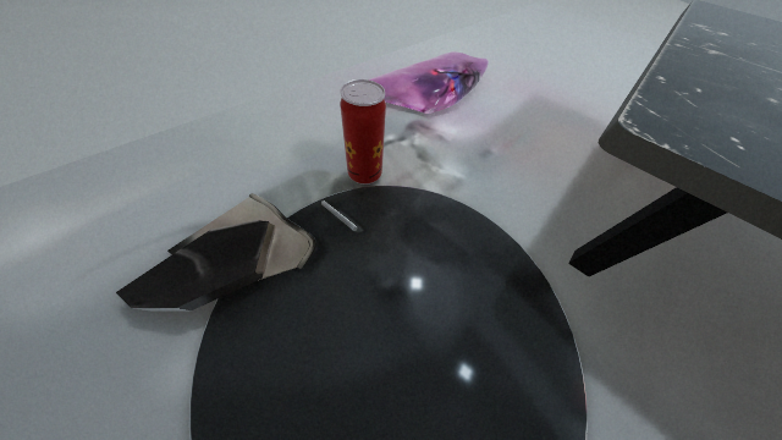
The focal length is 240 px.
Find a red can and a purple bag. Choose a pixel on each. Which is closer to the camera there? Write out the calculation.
Red can: at (362, 135), depth ≈ 31.1 cm
Purple bag: at (411, 87), depth ≈ 50.3 cm
Comparison: 31.1 < 50.3
Closer to the camera: red can
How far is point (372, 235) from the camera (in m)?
0.299
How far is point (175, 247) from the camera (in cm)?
31.0
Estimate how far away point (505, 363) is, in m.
0.235
